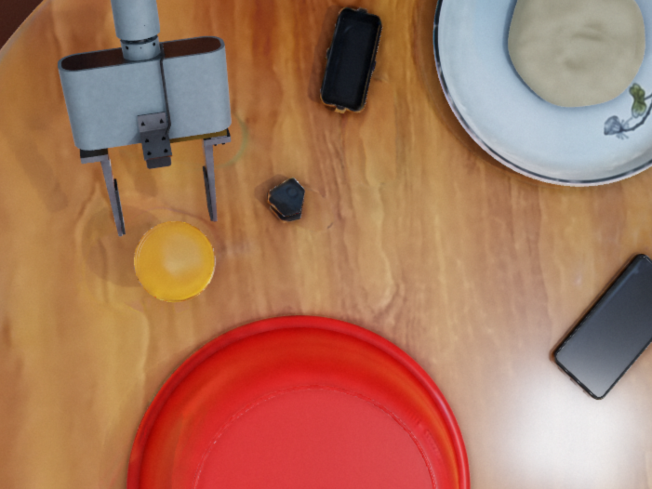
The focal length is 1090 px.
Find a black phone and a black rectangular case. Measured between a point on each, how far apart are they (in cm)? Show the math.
Black phone: pixel (624, 303), depth ≈ 128.4 cm
Black rectangular case: pixel (359, 64), depth ≈ 126.4 cm
Gap across the image ≈ 41.8 cm
Depth gap = 128.4 − 126.4 = 2.0 cm
Straight-line distance = √(gap across the image² + depth gap²) = √(41.8² + 2.0²) = 41.8 cm
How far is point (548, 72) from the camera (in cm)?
124.6
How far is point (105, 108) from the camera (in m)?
1.041
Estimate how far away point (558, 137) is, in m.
1.278
